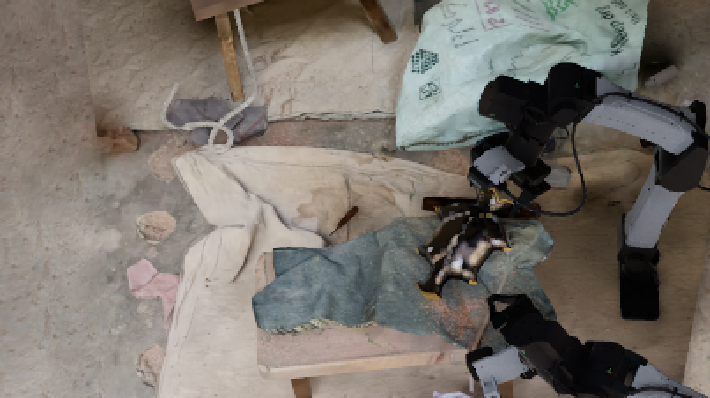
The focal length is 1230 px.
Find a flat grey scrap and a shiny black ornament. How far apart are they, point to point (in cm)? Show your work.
Flat grey scrap: at (180, 106), depth ≈ 254.2 cm
Shiny black ornament: at (473, 226), depth ≈ 197.4 cm
Difference in the image plane ≈ 62.1 cm
Depth difference = 254.2 − 197.4 = 56.8 cm
Distance = √(difference in the image plane² + depth difference²) = √(62.1² + 56.8²) = 84.2 cm
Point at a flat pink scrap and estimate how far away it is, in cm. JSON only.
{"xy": [145, 280], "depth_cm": 235.0}
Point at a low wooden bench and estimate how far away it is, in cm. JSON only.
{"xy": [293, 360], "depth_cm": 198.7}
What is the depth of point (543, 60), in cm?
243.9
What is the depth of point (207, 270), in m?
2.33
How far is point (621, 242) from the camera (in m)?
2.17
